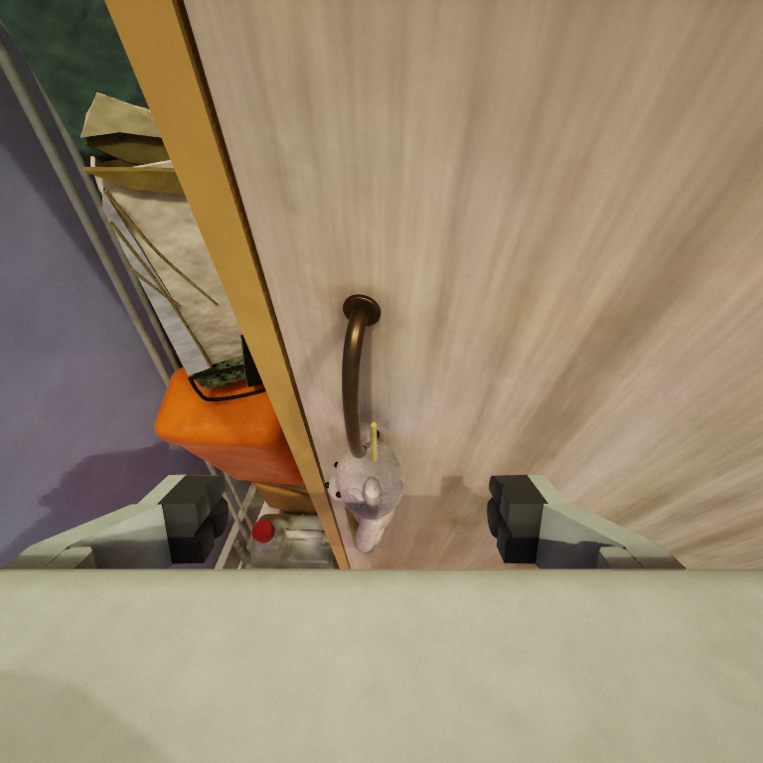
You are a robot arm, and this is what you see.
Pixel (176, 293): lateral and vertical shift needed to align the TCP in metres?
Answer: Translate 0.224 metres left and 0.044 metres up.
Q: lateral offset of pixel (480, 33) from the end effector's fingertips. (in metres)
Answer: 0.031 metres right, approximately.
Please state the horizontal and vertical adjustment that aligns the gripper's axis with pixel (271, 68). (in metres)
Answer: It's 0.024 metres left and 0.120 metres up in the gripper's frame.
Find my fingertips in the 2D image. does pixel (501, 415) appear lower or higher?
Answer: Pixel (501, 415) is higher in the 2D image.
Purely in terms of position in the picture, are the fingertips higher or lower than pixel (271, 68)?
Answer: The fingertips are lower in the picture.
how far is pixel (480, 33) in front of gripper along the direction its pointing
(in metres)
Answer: 0.011 metres along the approach axis.
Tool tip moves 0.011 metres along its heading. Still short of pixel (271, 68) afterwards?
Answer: Yes
